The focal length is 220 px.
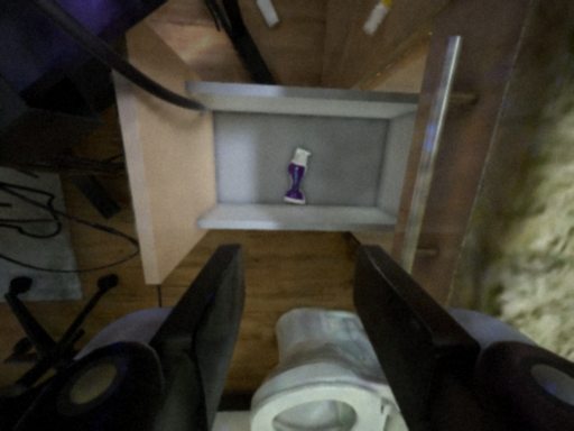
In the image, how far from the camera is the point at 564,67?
0.298 feet

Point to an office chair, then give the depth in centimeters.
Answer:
(35, 331), 90.2 centimeters

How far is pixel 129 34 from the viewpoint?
21.0 centimetres

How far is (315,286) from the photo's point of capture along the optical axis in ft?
3.519

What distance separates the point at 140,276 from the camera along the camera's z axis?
1016mm

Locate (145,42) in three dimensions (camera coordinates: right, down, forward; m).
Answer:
(-0.154, -0.189, 0.234)

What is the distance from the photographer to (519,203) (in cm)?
10.7

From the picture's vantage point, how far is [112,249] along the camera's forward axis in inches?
38.31

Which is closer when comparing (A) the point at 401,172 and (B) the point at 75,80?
(A) the point at 401,172

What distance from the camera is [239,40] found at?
723mm

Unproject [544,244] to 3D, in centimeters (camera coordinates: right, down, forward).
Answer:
(12.5, 1.4, 10.5)

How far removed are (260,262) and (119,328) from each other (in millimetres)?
1010

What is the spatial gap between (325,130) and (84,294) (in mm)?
1313

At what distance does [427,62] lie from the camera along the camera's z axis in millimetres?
218

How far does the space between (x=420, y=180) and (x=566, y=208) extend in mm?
84

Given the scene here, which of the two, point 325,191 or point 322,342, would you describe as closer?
point 325,191

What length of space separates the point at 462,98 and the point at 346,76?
1.245ft

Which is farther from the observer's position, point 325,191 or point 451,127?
point 325,191

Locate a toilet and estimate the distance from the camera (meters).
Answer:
(372, 409), 0.709 meters
